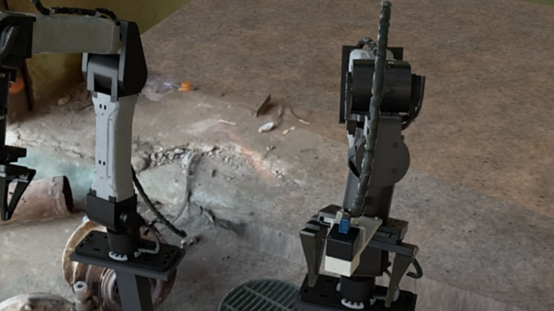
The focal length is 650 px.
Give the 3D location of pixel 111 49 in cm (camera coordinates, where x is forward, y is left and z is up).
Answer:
(106.5, 26.8, 17.2)

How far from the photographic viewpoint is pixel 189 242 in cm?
189.7

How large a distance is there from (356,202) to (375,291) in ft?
1.856

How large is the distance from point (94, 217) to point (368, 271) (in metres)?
0.508

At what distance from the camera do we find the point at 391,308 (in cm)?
112.7

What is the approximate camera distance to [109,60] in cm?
110.1

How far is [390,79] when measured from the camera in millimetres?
728

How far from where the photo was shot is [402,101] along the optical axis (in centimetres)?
73.2

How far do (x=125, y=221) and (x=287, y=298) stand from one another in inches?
18.43

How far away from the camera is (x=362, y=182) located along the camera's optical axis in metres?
0.622

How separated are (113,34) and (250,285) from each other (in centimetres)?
71.7

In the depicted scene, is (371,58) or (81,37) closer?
(371,58)

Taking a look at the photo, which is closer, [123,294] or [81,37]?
[81,37]

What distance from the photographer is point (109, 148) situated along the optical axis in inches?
44.98

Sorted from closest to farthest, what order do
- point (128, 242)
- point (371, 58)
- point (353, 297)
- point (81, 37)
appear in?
point (371, 58)
point (81, 37)
point (353, 297)
point (128, 242)

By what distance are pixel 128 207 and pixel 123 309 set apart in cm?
27.1

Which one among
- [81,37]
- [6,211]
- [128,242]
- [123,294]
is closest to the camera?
[6,211]

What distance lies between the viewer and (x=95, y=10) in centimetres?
105.5

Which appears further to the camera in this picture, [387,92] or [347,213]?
[387,92]

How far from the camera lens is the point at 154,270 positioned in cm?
123.8

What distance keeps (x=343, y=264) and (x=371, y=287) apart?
46.4 centimetres

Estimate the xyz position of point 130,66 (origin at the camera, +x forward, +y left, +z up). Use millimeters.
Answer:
(1092, 244, 148)

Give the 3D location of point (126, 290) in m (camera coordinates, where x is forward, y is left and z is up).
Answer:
(1.313, 0.302, -0.272)
